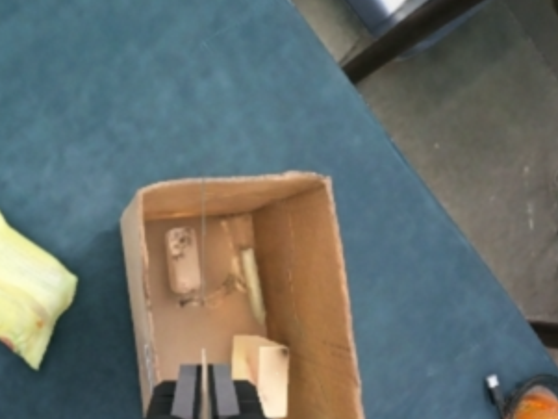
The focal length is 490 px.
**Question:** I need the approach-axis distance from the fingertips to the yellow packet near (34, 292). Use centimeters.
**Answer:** Around 26.0 centimeters

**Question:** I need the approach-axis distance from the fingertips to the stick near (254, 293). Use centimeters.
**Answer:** Around 31.8 centimeters

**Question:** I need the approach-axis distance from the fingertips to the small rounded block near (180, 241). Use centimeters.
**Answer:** Around 28.8 centimeters

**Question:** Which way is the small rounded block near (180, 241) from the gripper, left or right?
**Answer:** Left

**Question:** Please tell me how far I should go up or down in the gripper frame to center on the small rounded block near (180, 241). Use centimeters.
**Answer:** Up: 1.6 centimeters

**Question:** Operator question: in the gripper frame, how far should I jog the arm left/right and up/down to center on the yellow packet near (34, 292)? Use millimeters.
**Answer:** Left: 138 millimeters, down: 22 millimeters

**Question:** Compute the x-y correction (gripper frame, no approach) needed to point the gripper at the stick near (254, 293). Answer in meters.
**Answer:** Right: 0.049 meters, down: 0.037 meters

